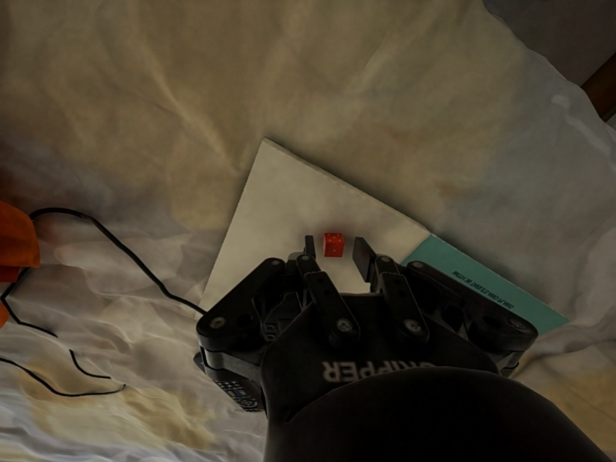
For the spot at x=253, y=276 versus the spot at x=469, y=190, the deeper object is the spot at x=469, y=190.
The depth of the black cable located at x=95, y=222 is one hundred sixty-six millimetres.
The depth offset of the spot at x=220, y=389 relative to the spot at x=183, y=358 is fifty-three millimetres.
Taking the spot at x=332, y=204 as the reference, the spot at x=53, y=278 is farther away by seventy-four millimetres.
As far as I can tell, the spot at x=369, y=195 is one hundred sixty-eight millimetres from the camera.
Taking depth into account, the black cable located at x=95, y=222 and the spot at x=253, y=276 are one hundred sixty-nine millimetres apart.
